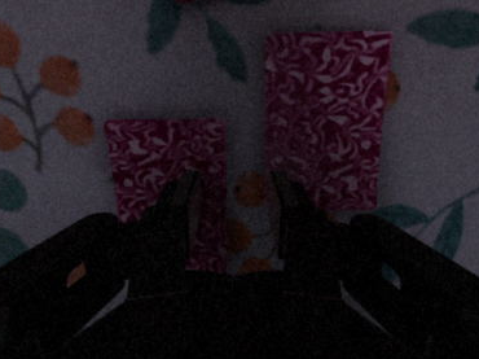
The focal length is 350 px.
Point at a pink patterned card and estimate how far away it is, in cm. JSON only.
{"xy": [338, 153], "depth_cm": 17.2}
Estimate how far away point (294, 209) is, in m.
0.116
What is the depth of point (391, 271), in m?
0.199
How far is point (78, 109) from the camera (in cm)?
16.7
